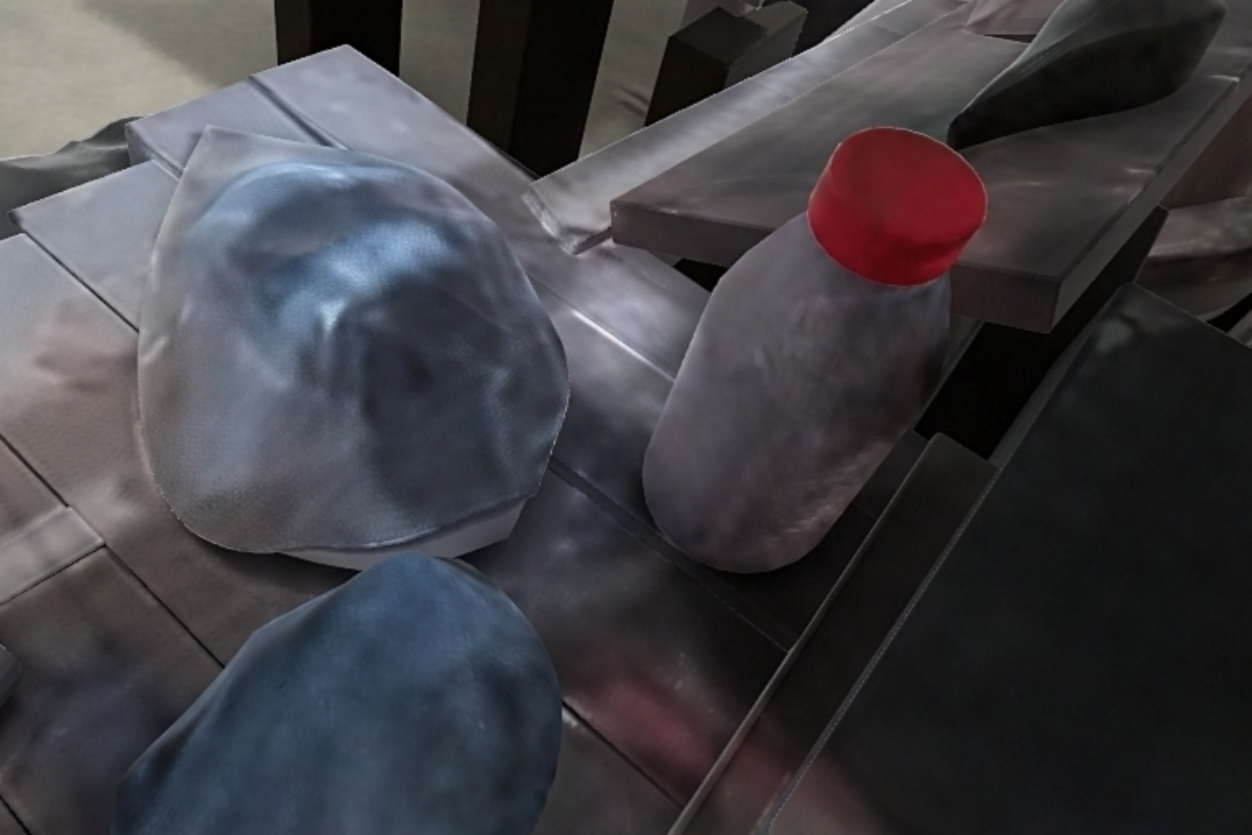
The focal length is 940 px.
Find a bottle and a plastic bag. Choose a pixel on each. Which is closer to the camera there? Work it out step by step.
Bottle: at (766, 461), depth ≈ 21.3 cm
Plastic bag: at (331, 362), depth ≈ 23.8 cm
Depths: 21.3 < 23.8
Answer: bottle
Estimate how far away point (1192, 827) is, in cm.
21.3
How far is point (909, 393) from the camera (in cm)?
20.1
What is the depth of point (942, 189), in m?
0.181
